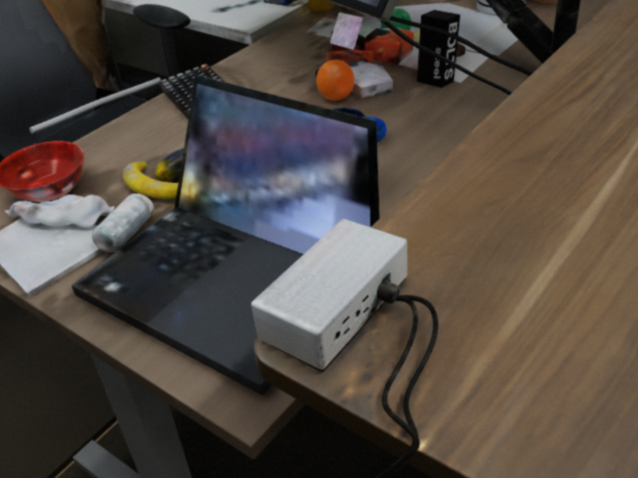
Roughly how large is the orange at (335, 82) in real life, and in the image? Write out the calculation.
True size ≈ 7.5 cm
Opposite edges: (335, 59), (335, 100)
Apparent size = 100 - 59 = 41 px
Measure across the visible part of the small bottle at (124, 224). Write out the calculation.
True size ≈ 4.6 cm
Opposite edges: (112, 212), (133, 233)
Apparent size = √((133 - 112)² + (233 - 212)²) = 30 px
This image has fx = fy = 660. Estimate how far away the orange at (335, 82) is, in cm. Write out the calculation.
Depth = focal length × true size / apparent size = 660 × 7.5 / 41 = 120.7 cm
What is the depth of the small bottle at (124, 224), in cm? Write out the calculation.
Depth = focal length × true size / apparent size = 660 × 4.6 / 30 = 101.2 cm
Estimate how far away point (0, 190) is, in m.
1.164
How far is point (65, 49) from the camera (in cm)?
186.1
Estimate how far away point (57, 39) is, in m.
1.841
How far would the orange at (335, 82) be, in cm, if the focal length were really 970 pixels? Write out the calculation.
Depth = focal length × true size / apparent size = 970 × 7.5 / 41 = 177.4 cm
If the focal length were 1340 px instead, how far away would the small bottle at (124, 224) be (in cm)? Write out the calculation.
Depth = focal length × true size / apparent size = 1340 × 4.6 / 30 = 205.5 cm
